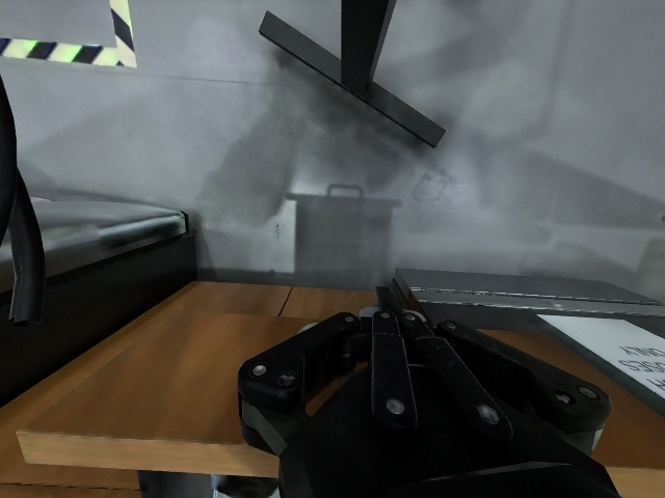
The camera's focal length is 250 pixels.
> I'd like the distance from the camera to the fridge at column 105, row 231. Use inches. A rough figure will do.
Approximately 22in.
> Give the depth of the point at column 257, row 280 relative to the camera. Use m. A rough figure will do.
0.97m from the camera.
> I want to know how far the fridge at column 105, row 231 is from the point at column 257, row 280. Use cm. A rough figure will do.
It's about 48cm.
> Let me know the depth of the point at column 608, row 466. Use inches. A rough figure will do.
I'd estimate 4in.
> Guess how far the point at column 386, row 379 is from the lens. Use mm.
Around 77mm.
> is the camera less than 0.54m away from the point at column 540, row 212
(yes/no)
no
